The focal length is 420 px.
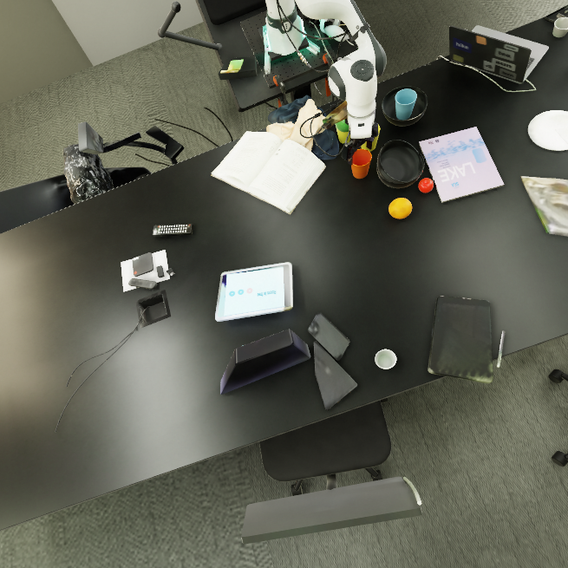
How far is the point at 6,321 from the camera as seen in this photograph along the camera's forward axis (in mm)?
1639

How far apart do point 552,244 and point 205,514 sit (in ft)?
5.90

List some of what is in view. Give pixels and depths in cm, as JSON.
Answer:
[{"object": "open laptop", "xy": [505, 63], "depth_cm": 169.1}, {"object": "black bowl", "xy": [401, 161], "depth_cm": 165.1}, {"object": "open white book", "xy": [286, 178], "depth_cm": 166.9}]

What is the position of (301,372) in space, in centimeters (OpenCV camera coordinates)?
(5.6, 29.8, 137.1)

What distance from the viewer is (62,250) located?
1.75m

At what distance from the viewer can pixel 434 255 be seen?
58.56 inches

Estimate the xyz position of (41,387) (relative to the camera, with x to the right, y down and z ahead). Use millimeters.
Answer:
(-902, 385, 1487)

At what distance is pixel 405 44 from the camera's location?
2.99 m

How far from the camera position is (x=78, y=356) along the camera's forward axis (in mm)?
1520

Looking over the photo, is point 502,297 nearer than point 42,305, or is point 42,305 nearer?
point 502,297

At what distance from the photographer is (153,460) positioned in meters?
1.31

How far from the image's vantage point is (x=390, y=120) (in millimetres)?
1719

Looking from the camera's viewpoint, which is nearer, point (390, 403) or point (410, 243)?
point (410, 243)

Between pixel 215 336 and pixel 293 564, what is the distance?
1.12 m

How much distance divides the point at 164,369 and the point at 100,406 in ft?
0.86

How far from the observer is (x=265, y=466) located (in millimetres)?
1495

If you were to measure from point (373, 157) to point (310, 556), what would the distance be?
5.557ft

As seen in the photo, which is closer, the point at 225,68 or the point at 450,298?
the point at 450,298
